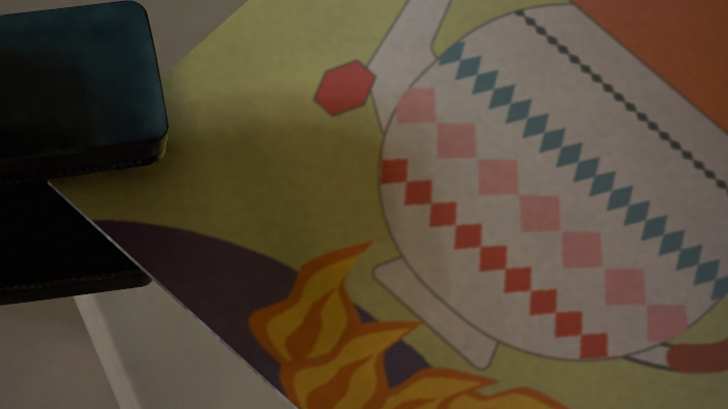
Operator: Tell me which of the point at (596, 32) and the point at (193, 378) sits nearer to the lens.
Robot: The point at (596, 32).
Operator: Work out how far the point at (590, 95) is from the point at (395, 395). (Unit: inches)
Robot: 2.1in.
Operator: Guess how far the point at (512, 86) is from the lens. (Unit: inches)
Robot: 20.1in.
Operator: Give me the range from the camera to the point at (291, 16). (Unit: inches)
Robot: 20.2in.
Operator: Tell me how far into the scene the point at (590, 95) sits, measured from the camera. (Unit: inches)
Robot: 20.1in.
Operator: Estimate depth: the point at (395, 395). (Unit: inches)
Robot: 19.3in.
